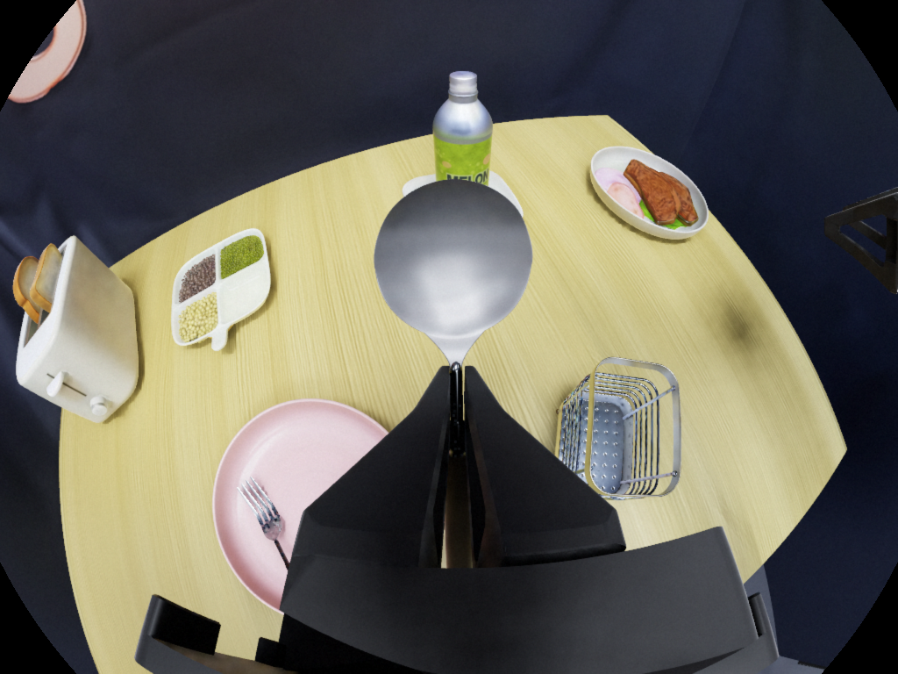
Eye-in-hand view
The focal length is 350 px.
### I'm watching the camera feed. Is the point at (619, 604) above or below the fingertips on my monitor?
below

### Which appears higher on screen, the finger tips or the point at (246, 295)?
the point at (246, 295)

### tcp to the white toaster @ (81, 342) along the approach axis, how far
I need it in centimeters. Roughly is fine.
9 centimeters

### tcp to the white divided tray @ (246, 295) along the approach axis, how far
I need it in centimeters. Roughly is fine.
25 centimeters

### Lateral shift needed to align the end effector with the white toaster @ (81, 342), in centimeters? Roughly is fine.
left by 42 centimeters

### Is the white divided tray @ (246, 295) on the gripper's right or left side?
left

